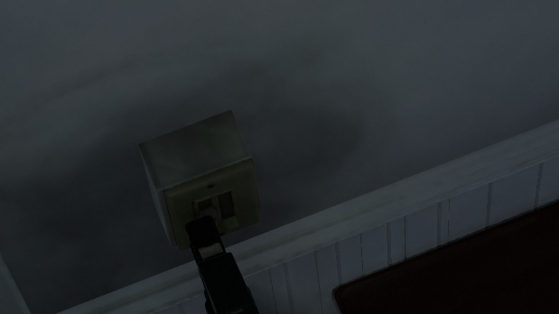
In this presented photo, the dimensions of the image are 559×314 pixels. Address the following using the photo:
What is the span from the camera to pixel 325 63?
146.0 centimetres

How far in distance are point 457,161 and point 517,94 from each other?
0.099m

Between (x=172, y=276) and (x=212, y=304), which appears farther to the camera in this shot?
(x=172, y=276)

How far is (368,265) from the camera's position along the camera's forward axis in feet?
6.049

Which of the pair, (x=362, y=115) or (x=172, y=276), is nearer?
(x=362, y=115)

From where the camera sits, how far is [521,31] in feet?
5.048

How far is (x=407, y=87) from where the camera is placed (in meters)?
1.549

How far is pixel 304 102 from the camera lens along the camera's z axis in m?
1.502

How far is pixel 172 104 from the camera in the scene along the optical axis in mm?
1423

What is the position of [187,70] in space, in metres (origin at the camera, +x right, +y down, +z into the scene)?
(-0.066, -0.062, 1.388)

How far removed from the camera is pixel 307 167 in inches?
63.27

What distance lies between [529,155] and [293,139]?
27.0cm

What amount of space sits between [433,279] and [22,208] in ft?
1.680

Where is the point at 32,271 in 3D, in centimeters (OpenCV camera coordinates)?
(-20.1, 9.3, 157.9)

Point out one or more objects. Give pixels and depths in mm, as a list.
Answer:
- wall light switch (229, 183): 1459 mm

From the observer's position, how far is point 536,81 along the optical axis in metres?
1.633

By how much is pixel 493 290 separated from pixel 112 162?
1.680ft
